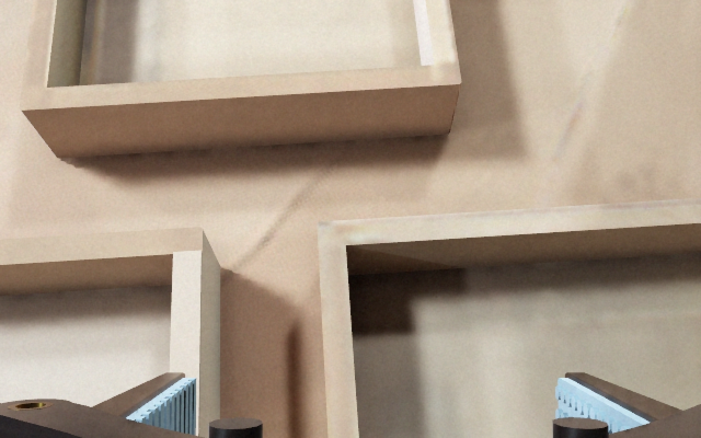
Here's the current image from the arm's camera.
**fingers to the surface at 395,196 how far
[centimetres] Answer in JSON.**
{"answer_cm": 15.2}

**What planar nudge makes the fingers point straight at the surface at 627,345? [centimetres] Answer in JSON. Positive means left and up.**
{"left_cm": -10.2, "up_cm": 0.5}

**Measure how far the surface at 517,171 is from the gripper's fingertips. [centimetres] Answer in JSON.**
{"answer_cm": 17.4}

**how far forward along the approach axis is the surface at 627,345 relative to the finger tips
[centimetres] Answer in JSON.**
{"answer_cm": 10.5}

